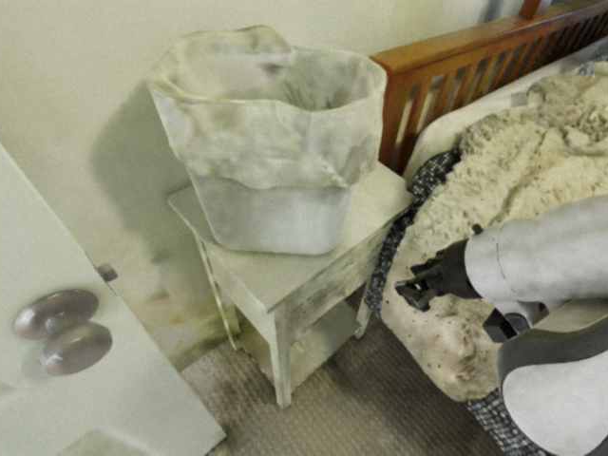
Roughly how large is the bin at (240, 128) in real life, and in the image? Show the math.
Actual span ≈ 32.1 cm
Opposite edges: (249, 250), (271, 27)
Span in the image = sqrt((271 - 249)^2 + (250 - 27)^2) = 224 px
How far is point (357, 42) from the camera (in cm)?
74.3
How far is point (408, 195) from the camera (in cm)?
71.2
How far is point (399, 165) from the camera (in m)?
0.936
